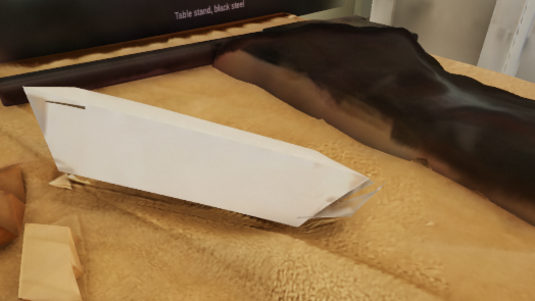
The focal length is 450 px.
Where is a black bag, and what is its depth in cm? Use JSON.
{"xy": [512, 166], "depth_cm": 29.7}
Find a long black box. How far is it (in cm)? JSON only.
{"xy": [0, 6], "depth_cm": 43.8}
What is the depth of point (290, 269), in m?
0.233
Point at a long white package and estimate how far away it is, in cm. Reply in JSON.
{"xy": [157, 141], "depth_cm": 24.4}
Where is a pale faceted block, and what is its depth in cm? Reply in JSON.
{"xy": [55, 279], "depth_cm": 21.5}
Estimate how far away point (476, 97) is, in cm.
33.1
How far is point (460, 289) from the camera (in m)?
0.242
